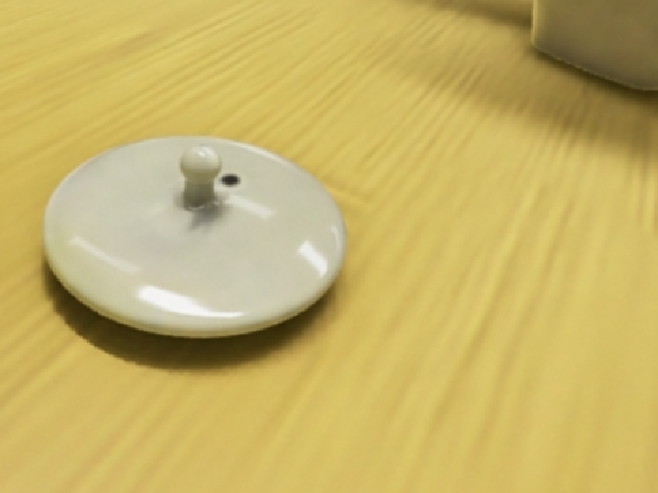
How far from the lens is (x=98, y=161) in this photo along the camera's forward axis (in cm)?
13.2

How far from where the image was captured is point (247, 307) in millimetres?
110

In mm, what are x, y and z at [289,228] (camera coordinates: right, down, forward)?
(-8, -3, 124)

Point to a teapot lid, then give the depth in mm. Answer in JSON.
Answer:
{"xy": [184, 253], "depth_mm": 113}

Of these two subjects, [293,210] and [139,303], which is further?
[293,210]

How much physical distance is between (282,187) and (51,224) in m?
0.044

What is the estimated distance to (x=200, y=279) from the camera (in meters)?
0.110

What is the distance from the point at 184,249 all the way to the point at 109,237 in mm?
13

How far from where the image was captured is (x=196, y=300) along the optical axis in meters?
0.108

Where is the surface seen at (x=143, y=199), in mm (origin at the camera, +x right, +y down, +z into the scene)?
(-35, -8, 122)

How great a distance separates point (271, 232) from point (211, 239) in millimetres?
11

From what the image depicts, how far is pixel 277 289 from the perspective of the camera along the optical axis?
11.3cm

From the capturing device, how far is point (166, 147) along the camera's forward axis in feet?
0.452

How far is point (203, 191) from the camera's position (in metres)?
0.120

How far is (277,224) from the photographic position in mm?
124
